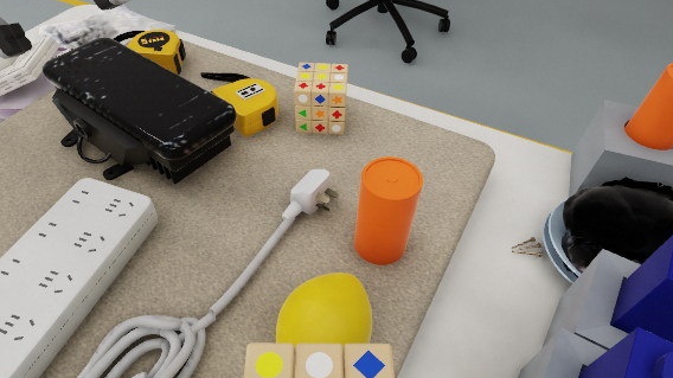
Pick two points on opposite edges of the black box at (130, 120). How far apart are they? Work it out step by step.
Actual size ≈ 20.8 cm
Endpoints: (42, 72), (206, 162)
Apparent size = √((206 − 42)² + (162 − 72)²) = 187 px
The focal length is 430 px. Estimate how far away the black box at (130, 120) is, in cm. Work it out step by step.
Depth = focal length × actual size / apparent size = 430 × 20.8 / 187 = 47.8 cm
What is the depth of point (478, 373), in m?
0.384
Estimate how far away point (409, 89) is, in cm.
187.9
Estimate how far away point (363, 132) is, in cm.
50.8
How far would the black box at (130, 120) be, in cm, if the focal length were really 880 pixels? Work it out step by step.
Depth = focal length × actual size / apparent size = 880 × 20.8 / 187 = 97.9 cm
